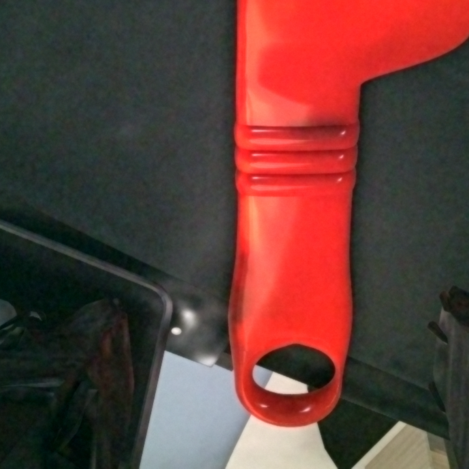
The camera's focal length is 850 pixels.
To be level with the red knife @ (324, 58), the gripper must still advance 2.0 in.
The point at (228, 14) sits 2.4 in from the gripper's fingertips.
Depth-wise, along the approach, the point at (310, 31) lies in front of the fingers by 2.0 in.
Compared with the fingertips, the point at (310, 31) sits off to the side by 0.3 in to the right.
